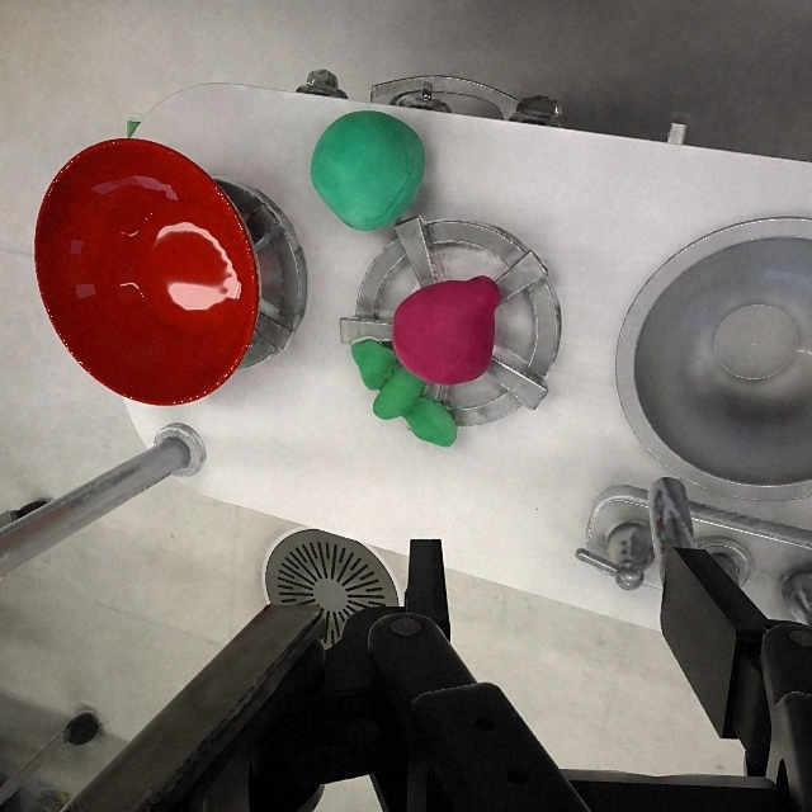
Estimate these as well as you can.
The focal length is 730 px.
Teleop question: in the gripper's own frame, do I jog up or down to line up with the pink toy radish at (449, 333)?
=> up
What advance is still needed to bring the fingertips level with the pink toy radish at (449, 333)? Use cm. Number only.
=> 25
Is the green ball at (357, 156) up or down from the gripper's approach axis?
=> up
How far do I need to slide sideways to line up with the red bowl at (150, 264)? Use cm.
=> 21 to the left
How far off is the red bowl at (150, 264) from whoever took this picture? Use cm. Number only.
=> 49
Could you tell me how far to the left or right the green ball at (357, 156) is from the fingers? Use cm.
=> 6 to the left
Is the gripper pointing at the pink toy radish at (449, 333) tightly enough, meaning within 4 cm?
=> yes
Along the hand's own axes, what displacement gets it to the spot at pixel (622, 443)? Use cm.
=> 10 to the right / 5 down / 29 forward
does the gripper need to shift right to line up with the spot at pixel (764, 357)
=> yes
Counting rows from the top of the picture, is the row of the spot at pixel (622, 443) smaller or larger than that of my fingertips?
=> smaller
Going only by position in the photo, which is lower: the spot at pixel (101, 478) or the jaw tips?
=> the jaw tips
